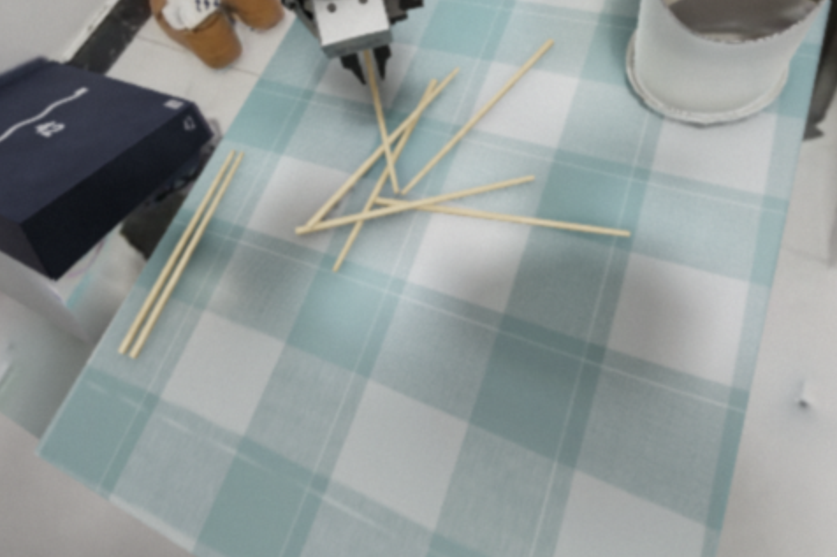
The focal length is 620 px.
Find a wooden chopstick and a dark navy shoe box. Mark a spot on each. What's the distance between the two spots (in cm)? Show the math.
Wooden chopstick: at (426, 208), depth ≈ 50.7 cm
Dark navy shoe box: at (25, 199), depth ≈ 84.0 cm
Offset across the image ≈ 50.9 cm
Depth offset = 84.0 - 50.7 = 33.3 cm
Total distance = √(offset across the image² + depth offset²) = √(50.9² + 33.3²) = 60.8 cm
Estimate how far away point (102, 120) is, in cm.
100.1
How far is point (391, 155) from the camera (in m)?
0.52
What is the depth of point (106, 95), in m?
1.07
